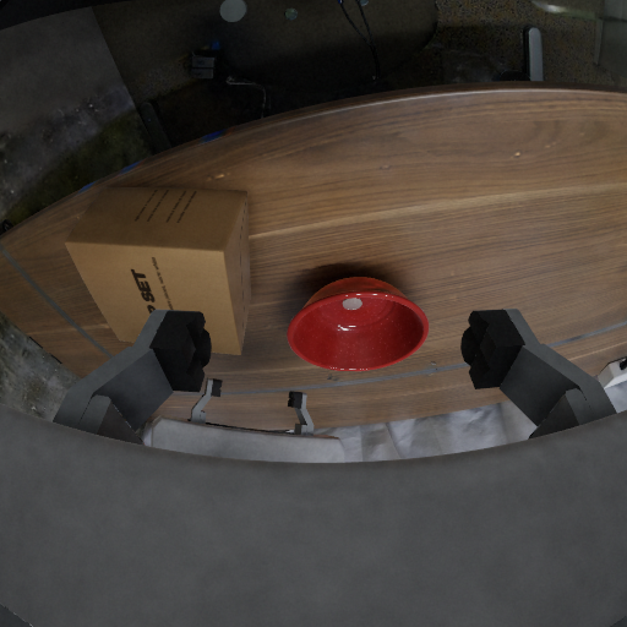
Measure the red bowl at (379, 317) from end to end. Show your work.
True span ≈ 15.2 cm
Edges: (289, 323), (428, 323)
Span in the image = 428 − 289 = 139 px
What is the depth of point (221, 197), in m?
0.28
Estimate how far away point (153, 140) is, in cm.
106.1
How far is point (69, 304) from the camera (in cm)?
42.9
